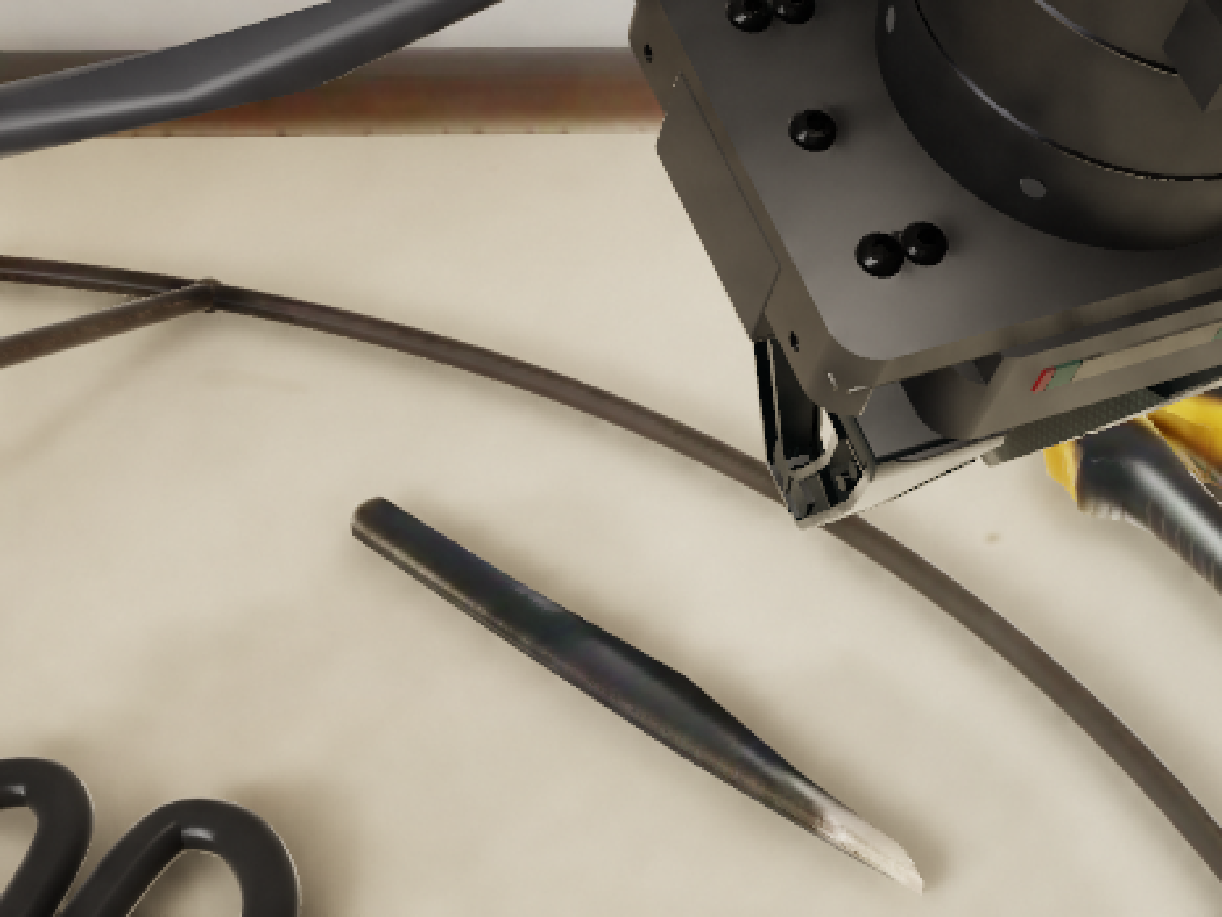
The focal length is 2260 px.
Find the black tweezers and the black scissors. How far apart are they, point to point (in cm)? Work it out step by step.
Black tweezers: at (587, 660), depth ≈ 39.9 cm
Black scissors: at (103, 892), depth ≈ 35.1 cm
Gap across the image ≈ 7.5 cm
Depth gap = 39.9 - 35.1 = 4.8 cm
Straight-line distance = sqrt(gap across the image^2 + depth gap^2) = sqrt(7.5^2 + 4.8^2) = 8.9 cm
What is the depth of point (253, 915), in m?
0.348
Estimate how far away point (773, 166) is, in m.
0.270
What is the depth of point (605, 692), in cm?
39.3
